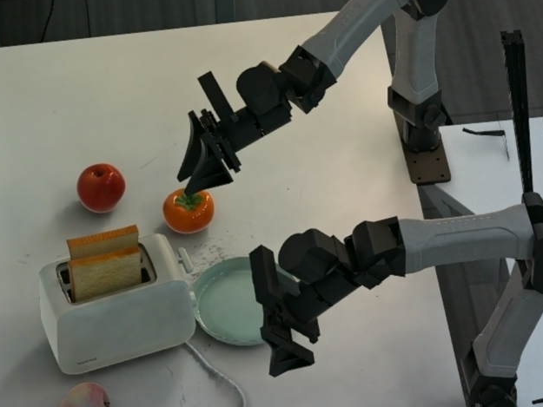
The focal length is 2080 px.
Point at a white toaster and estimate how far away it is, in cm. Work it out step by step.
Pixel: (83, 333)
Endpoints: (42, 324), (186, 283)
Apparent span = sqrt((186 - 42)^2 + (324 - 283)^2) = 150 px
Physical span ≈ 24.6 cm
Distance from the camera = focal length * physical span / apparent span = 2080 * 24.6 / 150 = 341.1 cm
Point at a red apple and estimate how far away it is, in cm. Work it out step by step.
Pixel: (102, 196)
Endpoints: (83, 204), (118, 170)
Apparent span = sqrt((118 - 83)^2 + (204 - 170)^2) = 49 px
Physical span ≈ 8.4 cm
Distance from the camera = focal length * physical span / apparent span = 2080 * 8.4 / 49 = 356.6 cm
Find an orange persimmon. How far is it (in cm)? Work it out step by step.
Pixel: (182, 213)
Endpoints: (162, 210), (214, 210)
Apparent span = 214 - 162 = 52 px
Physical span ≈ 8.7 cm
Distance from the camera = focal length * physical span / apparent span = 2080 * 8.7 / 52 = 348.0 cm
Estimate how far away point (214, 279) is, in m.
3.431
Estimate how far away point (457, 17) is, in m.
4.939
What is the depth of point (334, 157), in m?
3.609
